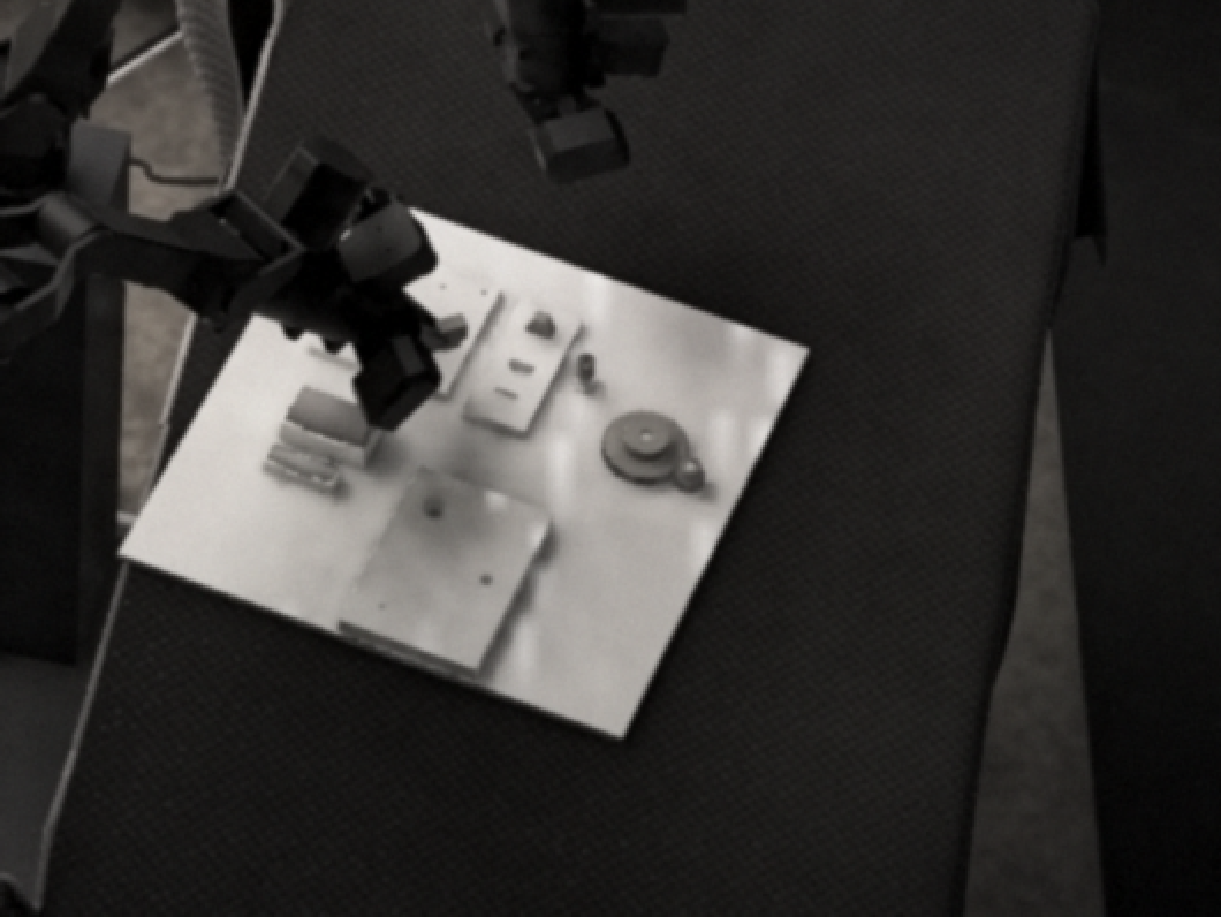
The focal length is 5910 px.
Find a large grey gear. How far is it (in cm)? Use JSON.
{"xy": [650, 466], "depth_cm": 426.3}
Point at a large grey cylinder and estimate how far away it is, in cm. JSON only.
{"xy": [321, 408], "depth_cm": 423.9}
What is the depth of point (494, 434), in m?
4.28
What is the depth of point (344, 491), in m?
4.23
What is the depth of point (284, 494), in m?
4.23
